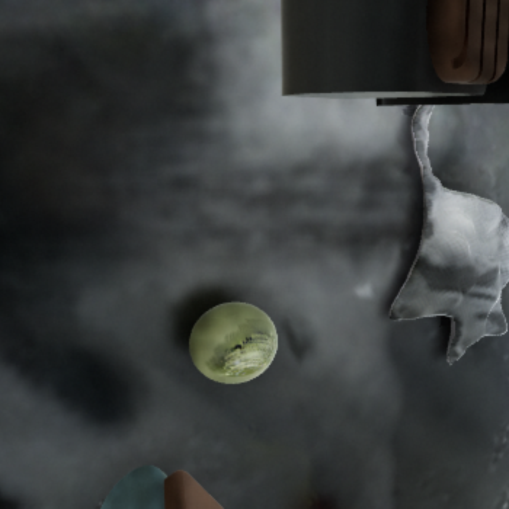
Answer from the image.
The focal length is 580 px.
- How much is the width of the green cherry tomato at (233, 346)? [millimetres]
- About 18 mm
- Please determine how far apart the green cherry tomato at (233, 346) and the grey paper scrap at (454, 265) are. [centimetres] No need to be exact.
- About 7 cm
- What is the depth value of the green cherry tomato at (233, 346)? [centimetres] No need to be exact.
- About 12 cm
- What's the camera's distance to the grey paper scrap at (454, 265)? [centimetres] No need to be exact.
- About 15 cm
